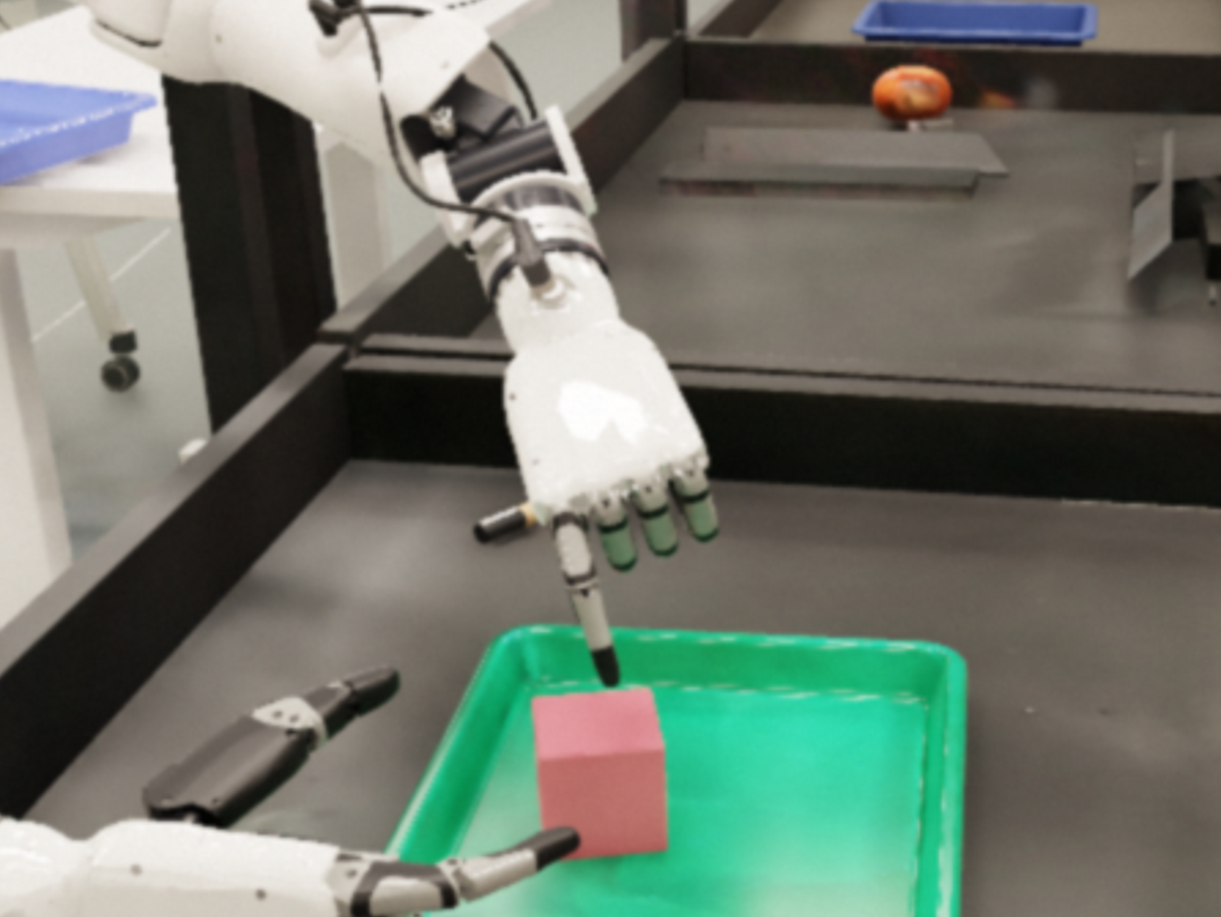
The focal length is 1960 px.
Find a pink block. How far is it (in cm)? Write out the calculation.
Pixel: (579, 789)
Edge pixels: (594, 693), (607, 856)
Size in the image = √((607 - 594)² + (856 - 693)²) = 164 px
Physical size ≈ 8.0 cm
Depth = focal length · physical size / size in the image = 1960 · 8.0 / 164 = 95.6 cm
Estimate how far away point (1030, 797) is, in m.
0.985
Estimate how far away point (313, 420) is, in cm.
132.2
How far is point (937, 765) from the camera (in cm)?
97.0
